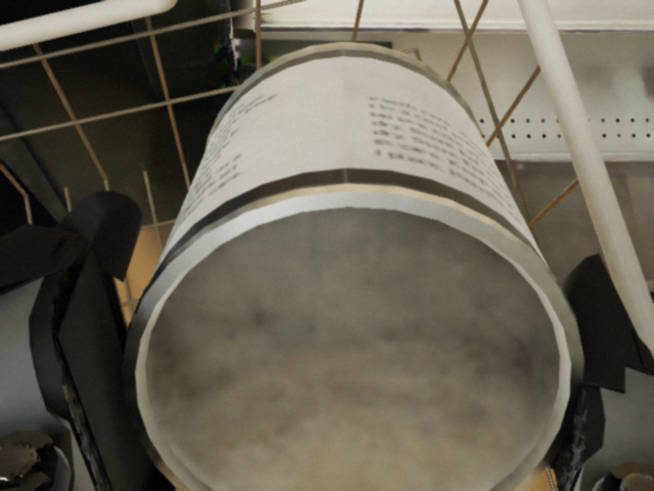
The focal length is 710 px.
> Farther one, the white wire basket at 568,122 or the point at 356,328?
the white wire basket at 568,122
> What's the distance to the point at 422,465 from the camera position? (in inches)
4.5 in
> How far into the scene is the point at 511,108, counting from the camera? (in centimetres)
29.7 cm
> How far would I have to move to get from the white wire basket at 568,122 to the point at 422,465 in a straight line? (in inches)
6.9 in
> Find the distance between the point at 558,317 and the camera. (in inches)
3.8 in
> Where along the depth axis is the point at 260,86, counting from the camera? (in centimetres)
14.6 cm
